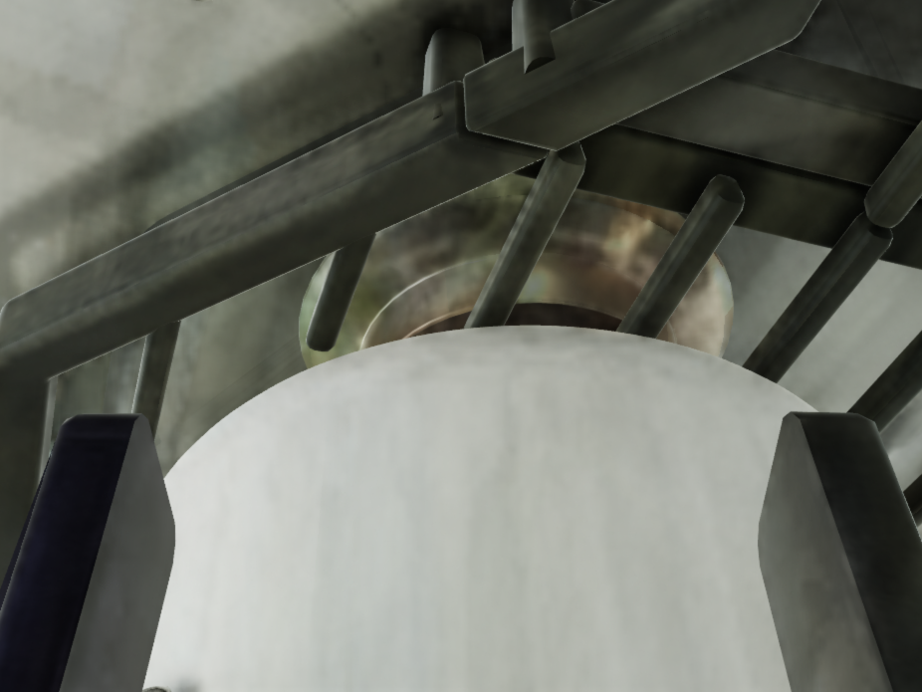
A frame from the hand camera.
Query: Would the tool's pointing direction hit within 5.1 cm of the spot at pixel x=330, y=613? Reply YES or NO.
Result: NO
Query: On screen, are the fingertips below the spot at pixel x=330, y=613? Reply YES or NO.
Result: NO.
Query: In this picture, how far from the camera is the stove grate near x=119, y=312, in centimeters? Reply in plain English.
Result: Its depth is about 25.6 cm.
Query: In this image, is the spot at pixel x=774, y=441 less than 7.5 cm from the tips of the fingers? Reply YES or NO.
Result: NO
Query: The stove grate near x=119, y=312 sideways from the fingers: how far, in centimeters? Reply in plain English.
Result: Roughly 7.3 cm to the left for the stove grate near x=119, y=312.
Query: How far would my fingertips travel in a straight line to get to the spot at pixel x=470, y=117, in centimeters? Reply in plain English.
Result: 11.9 cm.
